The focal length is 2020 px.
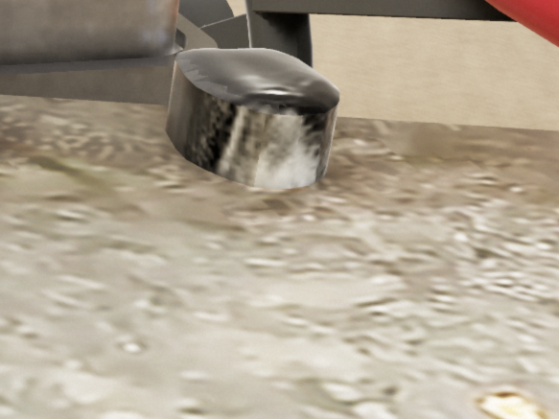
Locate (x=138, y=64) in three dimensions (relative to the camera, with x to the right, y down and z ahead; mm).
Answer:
(-36, -37, 513)

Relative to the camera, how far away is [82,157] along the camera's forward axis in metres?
0.305

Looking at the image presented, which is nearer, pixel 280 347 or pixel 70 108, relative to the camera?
pixel 280 347

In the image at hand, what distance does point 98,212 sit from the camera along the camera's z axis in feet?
0.944

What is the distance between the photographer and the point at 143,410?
23.8cm

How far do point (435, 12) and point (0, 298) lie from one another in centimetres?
139.7

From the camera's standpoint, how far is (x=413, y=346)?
26.2cm

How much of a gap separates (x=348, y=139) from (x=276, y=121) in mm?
30

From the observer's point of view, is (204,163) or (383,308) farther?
(204,163)

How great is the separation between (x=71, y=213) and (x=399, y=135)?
6.7 centimetres

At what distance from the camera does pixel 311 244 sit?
0.942 feet

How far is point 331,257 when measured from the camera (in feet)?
0.932

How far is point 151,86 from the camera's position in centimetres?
51.5

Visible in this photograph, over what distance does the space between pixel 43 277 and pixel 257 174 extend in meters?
0.047

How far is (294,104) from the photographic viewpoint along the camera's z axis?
29.9cm

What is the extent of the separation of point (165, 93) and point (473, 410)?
28.1 cm

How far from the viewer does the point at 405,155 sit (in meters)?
0.324

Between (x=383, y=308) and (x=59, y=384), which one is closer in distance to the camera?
(x=59, y=384)

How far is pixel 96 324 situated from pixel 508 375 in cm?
5.3

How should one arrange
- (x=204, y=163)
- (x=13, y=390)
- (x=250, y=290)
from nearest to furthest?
(x=13, y=390) → (x=250, y=290) → (x=204, y=163)

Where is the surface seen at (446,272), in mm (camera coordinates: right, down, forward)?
(23, 9, 284)

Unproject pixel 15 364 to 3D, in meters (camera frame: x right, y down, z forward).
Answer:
(-0.032, 0.019, 0.244)

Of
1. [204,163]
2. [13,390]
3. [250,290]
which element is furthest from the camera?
[204,163]
